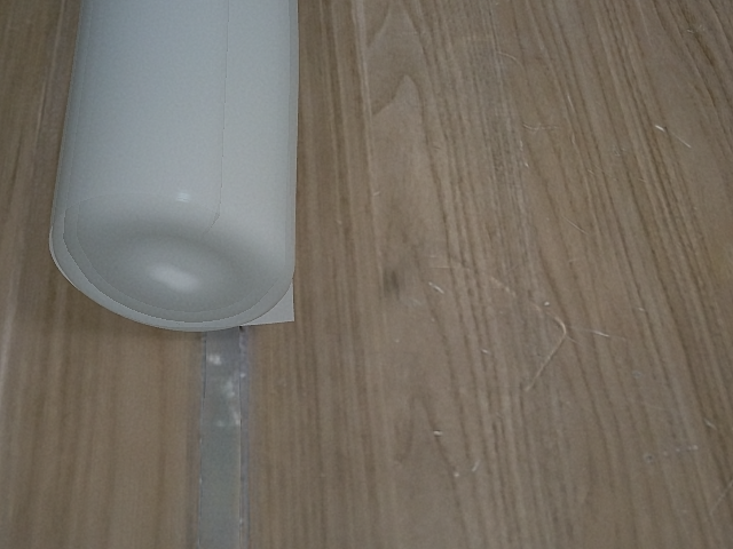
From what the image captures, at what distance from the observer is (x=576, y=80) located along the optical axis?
70.5cm

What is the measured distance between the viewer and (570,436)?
55.3 centimetres

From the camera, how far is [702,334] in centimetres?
59.8

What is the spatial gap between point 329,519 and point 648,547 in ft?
0.453

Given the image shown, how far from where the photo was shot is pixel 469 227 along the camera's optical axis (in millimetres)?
625

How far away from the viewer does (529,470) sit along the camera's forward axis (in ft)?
1.770

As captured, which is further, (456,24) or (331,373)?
(456,24)

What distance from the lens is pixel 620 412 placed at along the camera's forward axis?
0.564m

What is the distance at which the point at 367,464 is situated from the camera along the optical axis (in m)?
0.532

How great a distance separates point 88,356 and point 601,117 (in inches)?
12.56

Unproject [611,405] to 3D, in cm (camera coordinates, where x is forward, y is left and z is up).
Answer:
(56.6, -11.4, -6.1)

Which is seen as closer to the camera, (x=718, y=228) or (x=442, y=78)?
(x=718, y=228)

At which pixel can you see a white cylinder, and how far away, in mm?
(183, 221), 488 mm

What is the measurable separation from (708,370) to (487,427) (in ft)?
0.385

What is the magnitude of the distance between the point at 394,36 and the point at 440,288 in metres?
0.187

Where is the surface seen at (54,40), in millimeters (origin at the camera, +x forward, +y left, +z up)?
(678, 174, 131)

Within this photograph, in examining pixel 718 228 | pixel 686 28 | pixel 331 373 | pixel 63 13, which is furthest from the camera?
pixel 686 28

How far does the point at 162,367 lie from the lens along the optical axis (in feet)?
1.811
